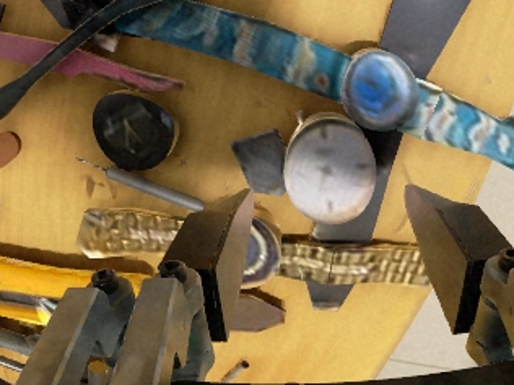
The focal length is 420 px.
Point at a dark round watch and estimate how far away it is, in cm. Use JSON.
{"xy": [137, 145], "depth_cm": 15.7}
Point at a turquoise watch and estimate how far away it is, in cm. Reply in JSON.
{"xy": [194, 26], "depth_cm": 14.4}
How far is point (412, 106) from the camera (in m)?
0.14
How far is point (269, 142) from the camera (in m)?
0.16
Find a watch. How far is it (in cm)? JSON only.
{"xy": [340, 174], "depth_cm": 15.1}
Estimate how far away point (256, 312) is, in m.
0.18
